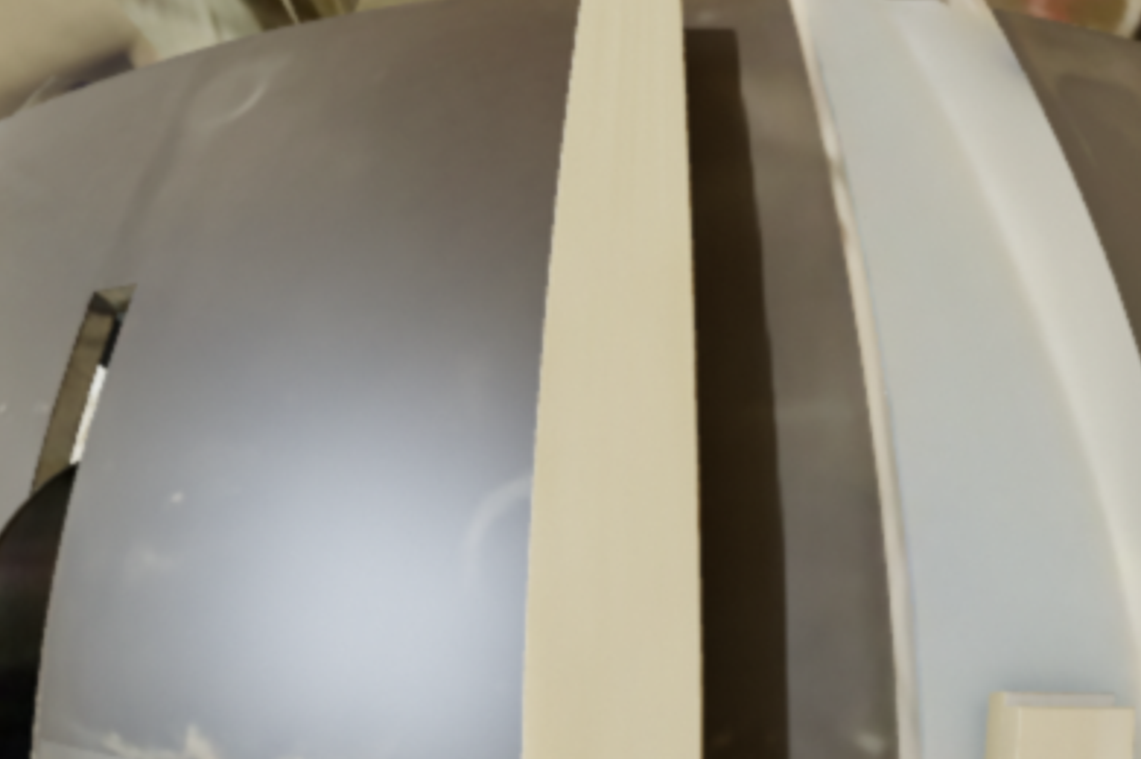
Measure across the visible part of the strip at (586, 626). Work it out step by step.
Real size ≈ 3.3 cm
Edge pixels: (525, 626), (699, 626)
Size in pixels = 699 - 525 = 174 px
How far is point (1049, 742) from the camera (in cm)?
13.8
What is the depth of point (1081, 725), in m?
0.14
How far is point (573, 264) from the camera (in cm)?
16.3
